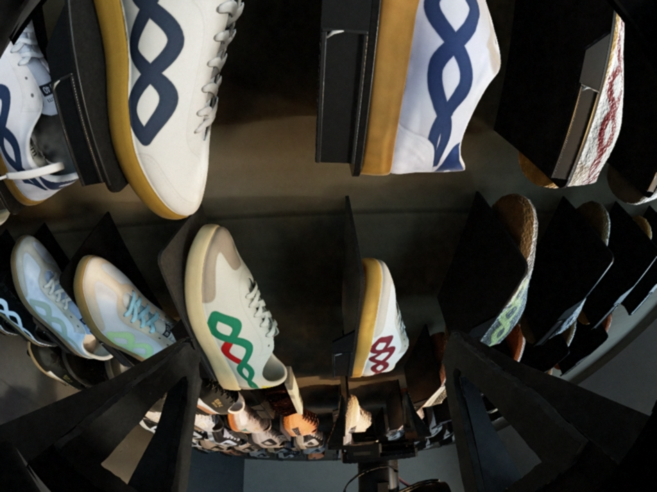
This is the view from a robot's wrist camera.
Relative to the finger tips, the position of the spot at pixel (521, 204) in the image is higher.
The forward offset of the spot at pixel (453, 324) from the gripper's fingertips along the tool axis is 236mm.
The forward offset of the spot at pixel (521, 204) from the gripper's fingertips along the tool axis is 182mm.
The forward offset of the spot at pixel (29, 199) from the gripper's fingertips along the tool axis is 106mm.
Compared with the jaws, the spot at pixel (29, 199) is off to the left.
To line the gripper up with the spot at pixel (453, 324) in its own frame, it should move 197mm right and 209mm down.
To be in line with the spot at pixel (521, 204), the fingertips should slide 212mm right.
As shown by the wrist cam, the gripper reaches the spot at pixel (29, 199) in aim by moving up.
